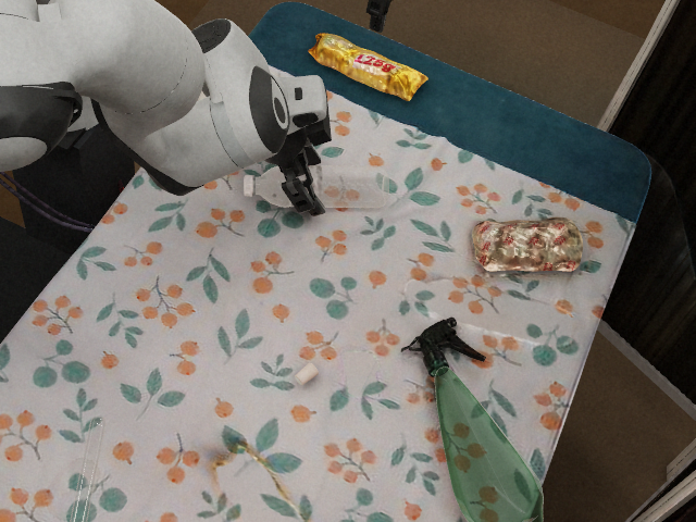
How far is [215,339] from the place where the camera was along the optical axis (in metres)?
1.339

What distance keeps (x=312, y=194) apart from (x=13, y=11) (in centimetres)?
61.6

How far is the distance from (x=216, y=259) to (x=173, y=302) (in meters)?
0.093

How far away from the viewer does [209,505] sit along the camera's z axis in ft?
3.975

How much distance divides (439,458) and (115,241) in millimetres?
539

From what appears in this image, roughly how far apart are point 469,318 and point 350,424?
0.795 feet

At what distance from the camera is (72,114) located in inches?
34.16

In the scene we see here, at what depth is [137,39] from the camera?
87.2cm

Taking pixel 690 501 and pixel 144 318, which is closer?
pixel 690 501

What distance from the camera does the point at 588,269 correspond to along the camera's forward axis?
1487mm

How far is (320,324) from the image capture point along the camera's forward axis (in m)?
1.373

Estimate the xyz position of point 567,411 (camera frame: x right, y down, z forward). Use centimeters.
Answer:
(29.6, 20.3, 134.9)

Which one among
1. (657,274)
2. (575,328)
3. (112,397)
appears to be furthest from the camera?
(657,274)

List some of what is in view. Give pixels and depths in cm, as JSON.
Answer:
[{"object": "glass tube", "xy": [92, 442], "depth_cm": 121.4}, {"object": "green spray bottle", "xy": [482, 464], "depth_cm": 120.1}, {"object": "shiny snack packet", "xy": [545, 252], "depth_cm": 146.1}, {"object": "yellow snack packet", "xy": [374, 64], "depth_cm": 162.7}]

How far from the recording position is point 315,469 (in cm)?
125.5

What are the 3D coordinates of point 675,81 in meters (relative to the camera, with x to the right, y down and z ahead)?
(0.516, -0.283, 1.574)

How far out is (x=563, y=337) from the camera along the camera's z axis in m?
1.413

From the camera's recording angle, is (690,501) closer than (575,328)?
Yes
